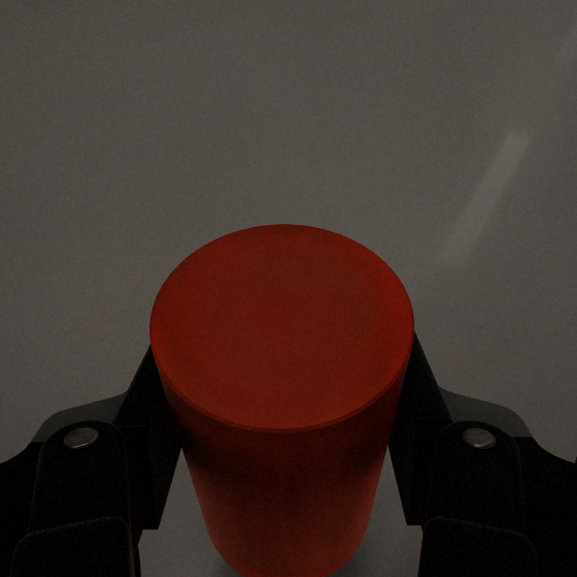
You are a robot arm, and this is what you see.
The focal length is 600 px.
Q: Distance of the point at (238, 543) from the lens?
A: It's 13.1 centimeters away.
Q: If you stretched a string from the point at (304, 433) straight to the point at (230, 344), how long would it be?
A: Around 2.0 centimeters, point to point.
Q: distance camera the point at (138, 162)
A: The camera is 32.5 centimeters from the point at (138, 162).
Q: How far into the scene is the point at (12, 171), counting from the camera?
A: That's 32.2 centimeters.
